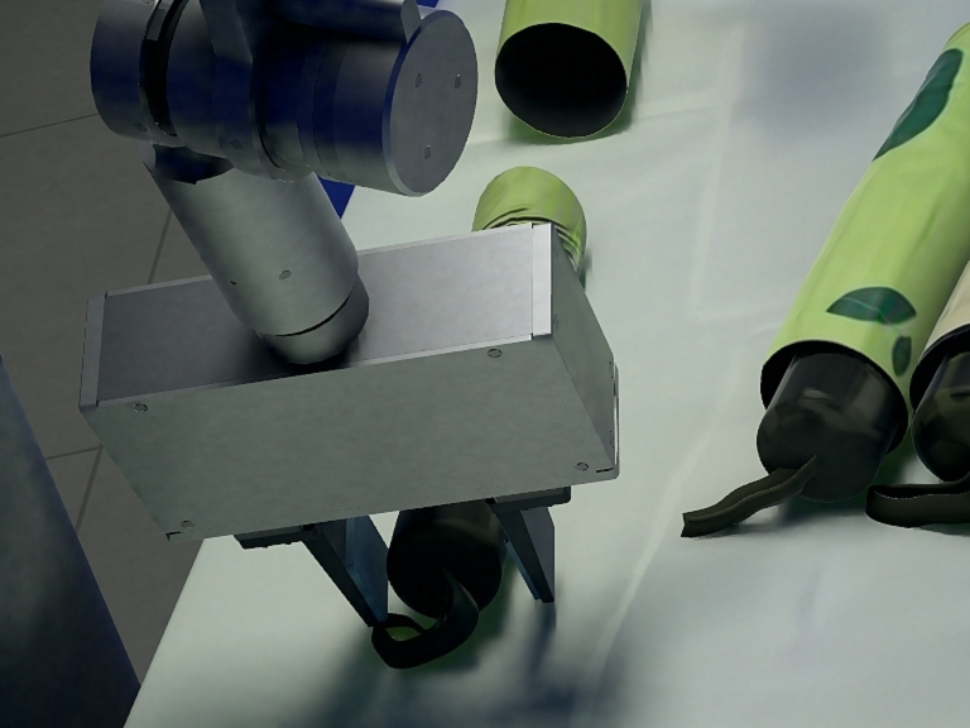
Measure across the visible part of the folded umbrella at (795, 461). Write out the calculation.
Physical span ≈ 3.8 cm
Edge pixels: (756, 434), (849, 499)
Span in pixels = √((849 − 756)² + (499 − 434)²) = 113 px
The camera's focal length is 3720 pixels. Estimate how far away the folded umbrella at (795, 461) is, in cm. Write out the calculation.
Distance from the camera = focal length × physical span ÷ span in pixels = 3720 × 3.8 ÷ 113 = 125.1 cm
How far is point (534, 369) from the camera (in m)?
1.128
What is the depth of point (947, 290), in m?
1.305
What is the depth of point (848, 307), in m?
1.274
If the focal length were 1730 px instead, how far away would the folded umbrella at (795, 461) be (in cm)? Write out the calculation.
Distance from the camera = focal length × physical span ÷ span in pixels = 1730 × 3.8 ÷ 113 = 58.2 cm
